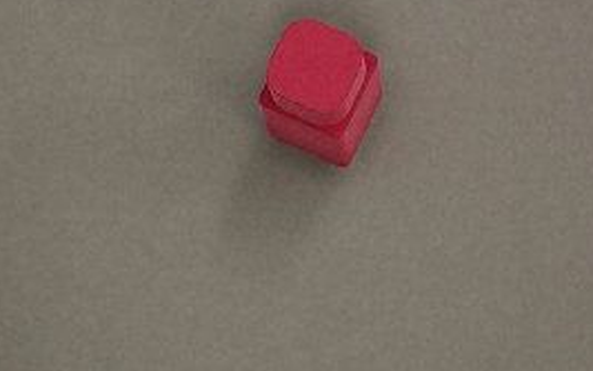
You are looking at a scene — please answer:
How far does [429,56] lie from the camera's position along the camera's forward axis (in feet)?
2.181

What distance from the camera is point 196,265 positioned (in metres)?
0.654

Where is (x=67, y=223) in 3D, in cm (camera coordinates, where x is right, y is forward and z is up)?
(-7.7, 66.1, -1.3)

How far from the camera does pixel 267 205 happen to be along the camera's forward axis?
0.657 m

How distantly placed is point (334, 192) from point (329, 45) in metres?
0.065

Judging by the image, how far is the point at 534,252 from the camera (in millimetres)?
647

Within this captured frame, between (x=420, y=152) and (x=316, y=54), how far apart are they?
66mm

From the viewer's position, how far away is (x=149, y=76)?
0.670 metres

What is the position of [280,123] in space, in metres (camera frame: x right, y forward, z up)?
(-0.005, 0.636, 0.020)

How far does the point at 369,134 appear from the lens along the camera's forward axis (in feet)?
2.165

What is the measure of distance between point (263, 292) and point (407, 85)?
85 millimetres

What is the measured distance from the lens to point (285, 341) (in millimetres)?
646

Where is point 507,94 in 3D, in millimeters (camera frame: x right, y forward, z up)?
(70, 660, 30)

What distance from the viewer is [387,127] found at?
0.660 meters

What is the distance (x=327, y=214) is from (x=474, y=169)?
0.050m

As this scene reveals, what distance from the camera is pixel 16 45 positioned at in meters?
0.676
